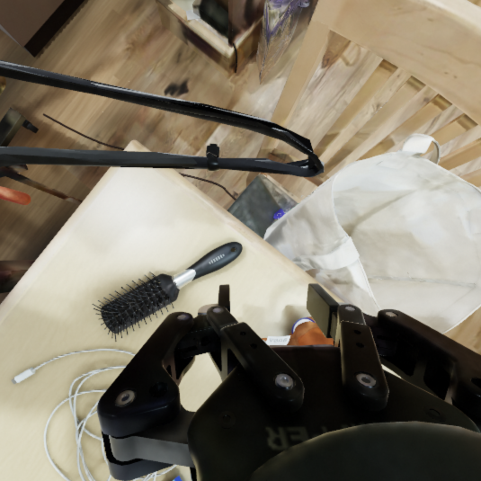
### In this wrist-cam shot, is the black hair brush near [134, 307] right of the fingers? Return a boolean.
false

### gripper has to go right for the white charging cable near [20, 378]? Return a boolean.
false

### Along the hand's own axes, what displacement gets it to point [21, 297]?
0.338 metres left; 0.071 metres down; 0.145 metres forward

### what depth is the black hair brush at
approx. 0.313 metres

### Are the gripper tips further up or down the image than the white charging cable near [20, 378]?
up

